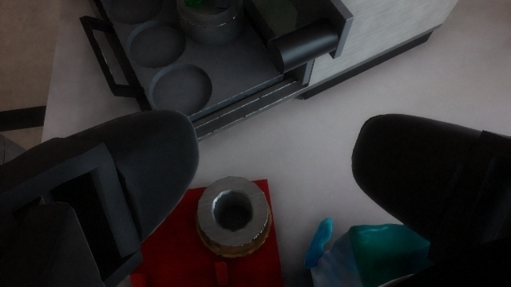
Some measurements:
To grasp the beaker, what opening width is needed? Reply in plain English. The beaker has a width of 0.040 metres.
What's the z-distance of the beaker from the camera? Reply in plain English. In this image, the depth of the beaker is roughly 0.233 metres.
